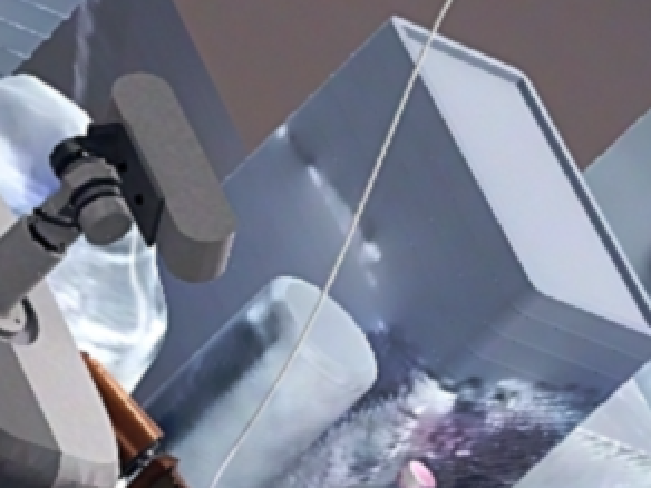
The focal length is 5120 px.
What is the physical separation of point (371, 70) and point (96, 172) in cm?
145.8

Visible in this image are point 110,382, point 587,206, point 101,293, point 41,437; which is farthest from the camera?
point 587,206

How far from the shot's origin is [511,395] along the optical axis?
15.462 ft

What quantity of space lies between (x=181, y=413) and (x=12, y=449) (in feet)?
4.203

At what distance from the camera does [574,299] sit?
15.265 feet

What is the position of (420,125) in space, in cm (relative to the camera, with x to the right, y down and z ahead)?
(8.8, -11.0, 475.0)

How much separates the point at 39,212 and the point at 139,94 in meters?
0.113

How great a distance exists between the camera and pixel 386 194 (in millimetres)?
4755

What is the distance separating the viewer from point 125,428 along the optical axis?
4001mm

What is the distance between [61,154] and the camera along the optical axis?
3.388 meters

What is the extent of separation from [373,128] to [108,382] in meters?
0.831

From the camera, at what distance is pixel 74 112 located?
4657mm

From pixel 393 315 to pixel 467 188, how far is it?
13.6 centimetres

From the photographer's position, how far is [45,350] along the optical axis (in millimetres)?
3430

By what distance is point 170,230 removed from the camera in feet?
11.028

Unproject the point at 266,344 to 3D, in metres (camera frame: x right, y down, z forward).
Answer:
(-0.052, 0.089, 4.545)

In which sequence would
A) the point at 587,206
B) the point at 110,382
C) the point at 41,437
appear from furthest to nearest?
1. the point at 587,206
2. the point at 110,382
3. the point at 41,437

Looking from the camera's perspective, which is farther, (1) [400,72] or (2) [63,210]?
(1) [400,72]

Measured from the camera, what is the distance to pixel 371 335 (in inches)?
185.98

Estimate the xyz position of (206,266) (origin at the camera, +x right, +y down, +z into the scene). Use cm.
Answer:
(-7.8, 1.5, 336.5)

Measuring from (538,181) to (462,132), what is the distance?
9.9 cm

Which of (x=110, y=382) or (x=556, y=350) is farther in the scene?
(x=556, y=350)
